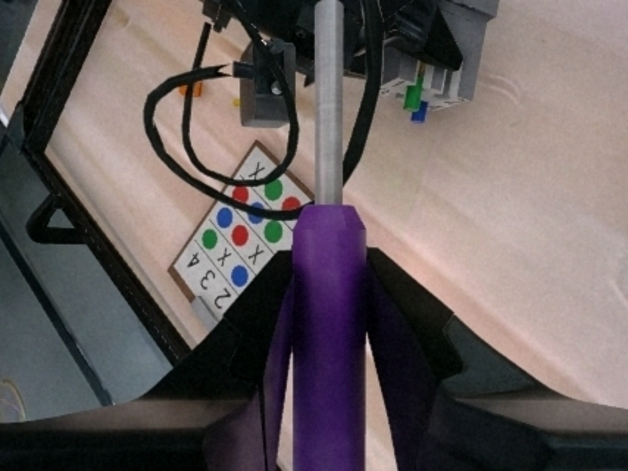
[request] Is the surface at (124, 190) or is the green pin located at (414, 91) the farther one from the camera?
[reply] I think the surface at (124, 190).
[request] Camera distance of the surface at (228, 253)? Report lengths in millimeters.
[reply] 422mm.
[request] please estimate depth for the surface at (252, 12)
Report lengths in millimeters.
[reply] 221mm or so.
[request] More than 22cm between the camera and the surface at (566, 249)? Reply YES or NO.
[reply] YES
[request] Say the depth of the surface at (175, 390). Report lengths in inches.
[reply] Looks like 2.3in.
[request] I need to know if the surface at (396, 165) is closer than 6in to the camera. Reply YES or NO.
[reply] NO
